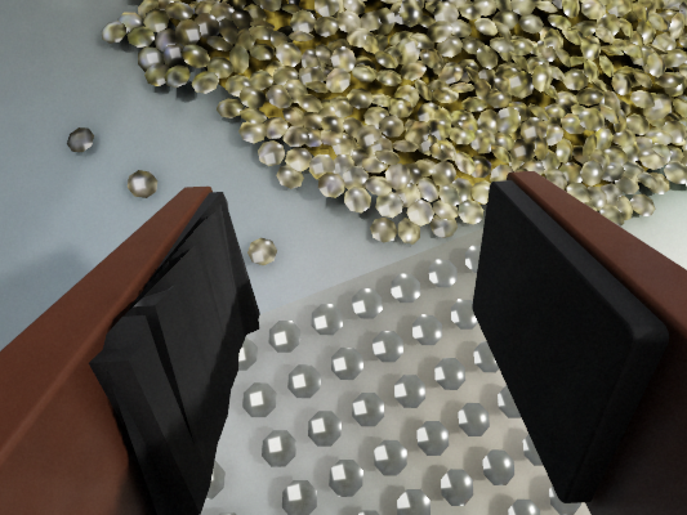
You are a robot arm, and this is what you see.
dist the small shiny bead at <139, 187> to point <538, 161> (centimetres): 18.9
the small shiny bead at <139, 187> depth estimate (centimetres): 18.1
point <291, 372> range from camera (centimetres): 16.4
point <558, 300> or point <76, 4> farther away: point <76, 4>
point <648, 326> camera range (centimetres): 3.2
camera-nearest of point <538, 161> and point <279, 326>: point <279, 326>
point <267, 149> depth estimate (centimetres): 18.9
